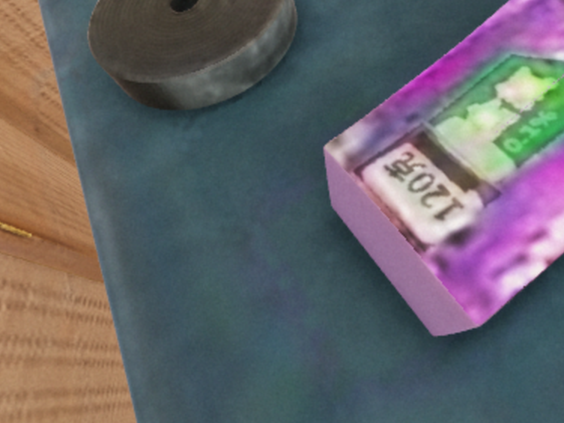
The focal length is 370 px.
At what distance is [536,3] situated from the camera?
0.08m

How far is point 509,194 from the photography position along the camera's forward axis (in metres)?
0.07

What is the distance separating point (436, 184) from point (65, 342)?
67.3 centimetres

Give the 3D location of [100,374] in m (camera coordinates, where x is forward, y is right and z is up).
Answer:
(0.694, -0.263, -0.253)

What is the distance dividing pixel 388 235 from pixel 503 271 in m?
0.03

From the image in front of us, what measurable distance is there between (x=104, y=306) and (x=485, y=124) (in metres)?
0.72

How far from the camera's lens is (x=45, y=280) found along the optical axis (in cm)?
60.2

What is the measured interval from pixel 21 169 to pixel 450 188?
82.1 cm

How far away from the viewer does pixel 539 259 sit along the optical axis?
0.06 m

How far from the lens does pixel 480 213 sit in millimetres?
68

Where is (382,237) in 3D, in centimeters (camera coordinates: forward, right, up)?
(8.5, 2.6, -0.6)

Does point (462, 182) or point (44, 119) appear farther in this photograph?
point (44, 119)

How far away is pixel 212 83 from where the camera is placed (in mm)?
147

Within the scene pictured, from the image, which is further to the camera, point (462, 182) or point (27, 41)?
point (27, 41)

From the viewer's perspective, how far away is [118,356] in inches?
28.67

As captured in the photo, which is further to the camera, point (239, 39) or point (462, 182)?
point (239, 39)

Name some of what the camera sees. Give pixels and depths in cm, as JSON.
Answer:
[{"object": "black round disc", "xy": [157, 18], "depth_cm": 16.1}, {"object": "purple toothpaste carton", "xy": [498, 158], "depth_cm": 7.1}]

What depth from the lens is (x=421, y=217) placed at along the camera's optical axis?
7.2cm
